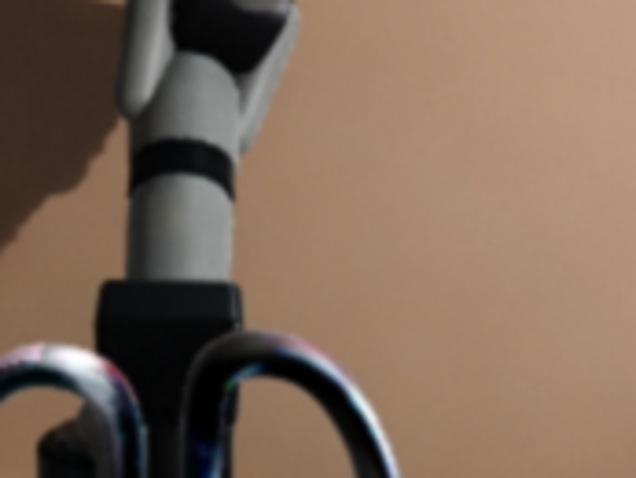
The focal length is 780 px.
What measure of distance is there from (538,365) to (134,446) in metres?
0.609

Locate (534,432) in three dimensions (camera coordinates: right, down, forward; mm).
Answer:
(169, 161, 702)

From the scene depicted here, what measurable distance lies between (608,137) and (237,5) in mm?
359

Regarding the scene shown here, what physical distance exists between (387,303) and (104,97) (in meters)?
0.287

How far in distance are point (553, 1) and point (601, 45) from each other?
0.051 metres

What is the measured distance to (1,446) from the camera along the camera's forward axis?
0.618 meters

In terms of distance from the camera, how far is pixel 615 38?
0.690m

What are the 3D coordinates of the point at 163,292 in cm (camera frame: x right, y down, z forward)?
(-4.5, 1.5, 21.8)

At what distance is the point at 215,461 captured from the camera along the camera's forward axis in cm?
13.0

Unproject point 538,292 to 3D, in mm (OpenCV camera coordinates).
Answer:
(169, 45, 693)

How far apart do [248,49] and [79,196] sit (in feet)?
0.715

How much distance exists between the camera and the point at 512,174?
682 millimetres

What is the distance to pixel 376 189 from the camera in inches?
26.09

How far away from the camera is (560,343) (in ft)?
2.295

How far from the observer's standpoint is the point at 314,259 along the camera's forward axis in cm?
65.7

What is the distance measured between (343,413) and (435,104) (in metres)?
0.557

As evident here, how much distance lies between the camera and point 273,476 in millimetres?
664

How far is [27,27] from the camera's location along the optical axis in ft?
1.964
